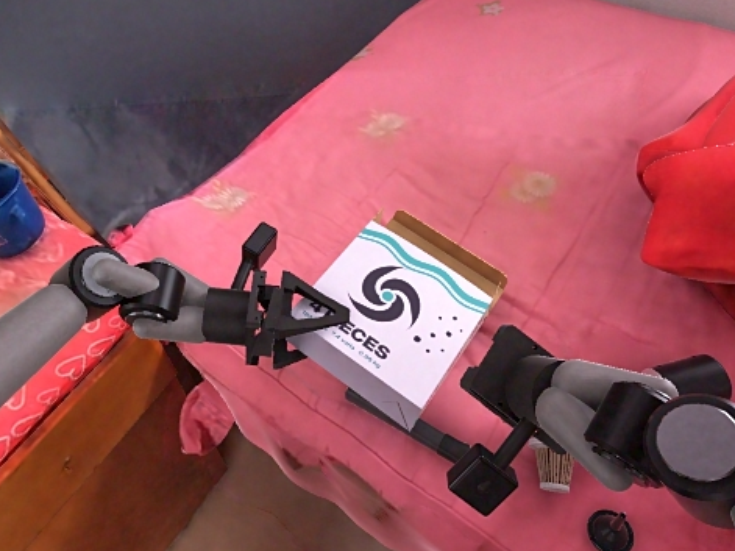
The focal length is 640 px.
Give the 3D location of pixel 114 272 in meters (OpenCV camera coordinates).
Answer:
(-0.236, -0.003, 0.583)

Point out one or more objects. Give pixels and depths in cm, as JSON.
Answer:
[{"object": "blue container", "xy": [13, 211], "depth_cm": 74.4}]

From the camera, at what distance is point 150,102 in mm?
898

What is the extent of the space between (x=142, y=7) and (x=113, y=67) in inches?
4.08

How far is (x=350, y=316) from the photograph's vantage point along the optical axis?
2.155 feet

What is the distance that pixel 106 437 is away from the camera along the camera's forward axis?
80.0 centimetres

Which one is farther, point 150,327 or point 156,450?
point 156,450

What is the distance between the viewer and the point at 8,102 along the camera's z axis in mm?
781

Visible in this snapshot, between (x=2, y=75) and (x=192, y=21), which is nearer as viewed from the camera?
(x=2, y=75)

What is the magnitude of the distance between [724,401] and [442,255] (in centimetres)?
40.1

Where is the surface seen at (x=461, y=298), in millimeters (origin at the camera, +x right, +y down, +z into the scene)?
(96, 23, 690)

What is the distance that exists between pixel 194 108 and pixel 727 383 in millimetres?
768

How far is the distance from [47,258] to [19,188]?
0.094m

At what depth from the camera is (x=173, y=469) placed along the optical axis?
3.450 feet

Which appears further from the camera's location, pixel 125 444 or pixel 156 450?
pixel 156 450

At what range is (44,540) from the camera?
2.738 ft

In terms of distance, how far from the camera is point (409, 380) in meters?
0.629

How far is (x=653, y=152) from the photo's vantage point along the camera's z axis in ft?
2.569
